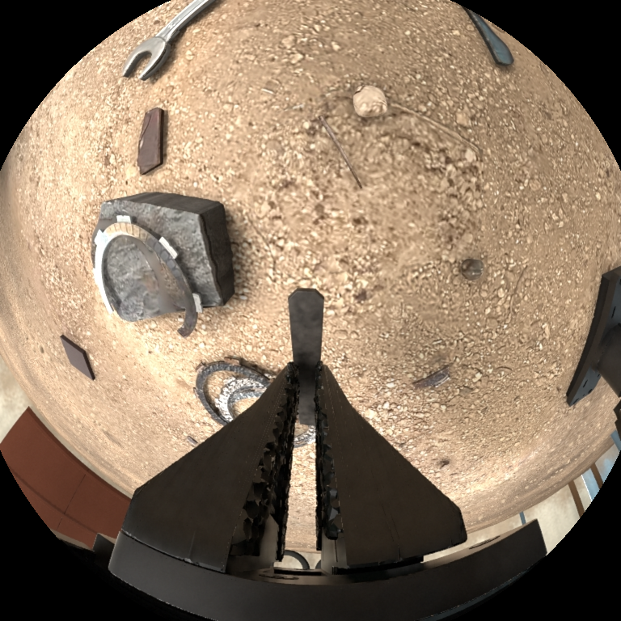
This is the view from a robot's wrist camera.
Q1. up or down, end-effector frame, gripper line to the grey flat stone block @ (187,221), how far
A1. up 0.06 metres

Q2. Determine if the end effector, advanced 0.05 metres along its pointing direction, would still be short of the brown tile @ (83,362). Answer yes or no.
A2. yes

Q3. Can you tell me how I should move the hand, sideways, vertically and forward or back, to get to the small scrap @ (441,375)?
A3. right 0.12 metres / down 0.07 metres / forward 0.06 metres

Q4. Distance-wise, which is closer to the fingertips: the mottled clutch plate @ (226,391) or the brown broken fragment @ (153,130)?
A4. the mottled clutch plate

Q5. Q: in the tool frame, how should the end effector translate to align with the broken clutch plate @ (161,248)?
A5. left 0.09 metres / up 0.04 metres

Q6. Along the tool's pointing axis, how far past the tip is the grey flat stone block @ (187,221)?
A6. around 0.05 metres

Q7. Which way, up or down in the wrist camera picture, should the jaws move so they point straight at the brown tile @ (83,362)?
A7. down

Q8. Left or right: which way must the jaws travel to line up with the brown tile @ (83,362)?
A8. left

